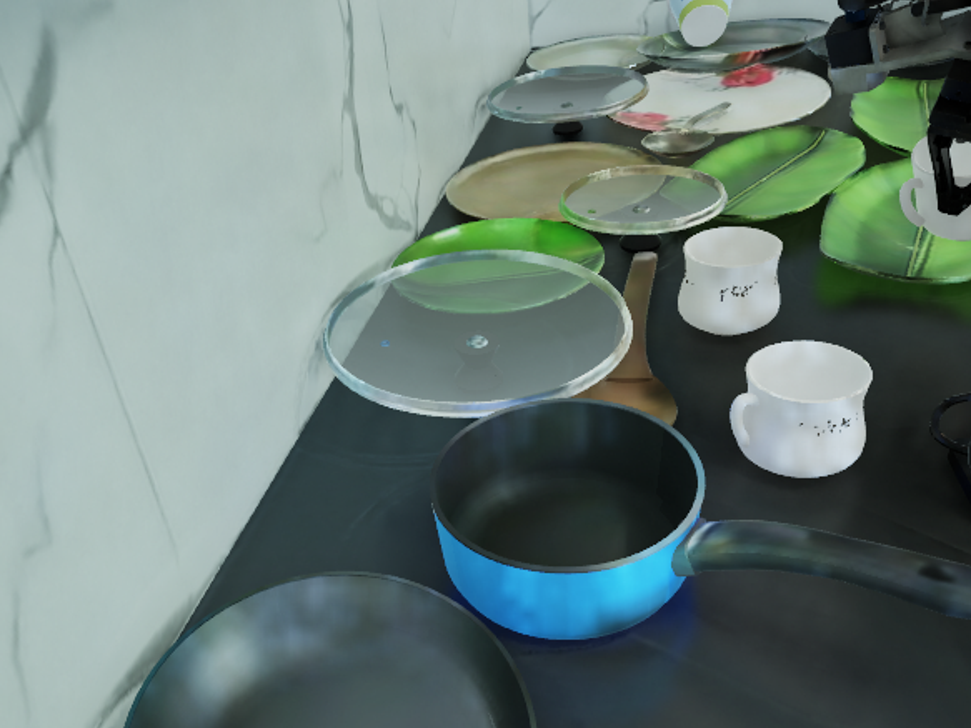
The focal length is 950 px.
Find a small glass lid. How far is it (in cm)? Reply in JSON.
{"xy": [608, 192], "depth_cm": 89.6}
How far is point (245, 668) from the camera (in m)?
0.505
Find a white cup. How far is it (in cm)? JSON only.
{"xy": [717, 282], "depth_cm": 70.0}
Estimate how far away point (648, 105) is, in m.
1.181
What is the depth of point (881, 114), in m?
1.036
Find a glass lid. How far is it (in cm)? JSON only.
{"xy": [595, 87], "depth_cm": 116.9}
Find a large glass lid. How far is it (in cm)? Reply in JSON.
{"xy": [445, 314], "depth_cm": 74.4}
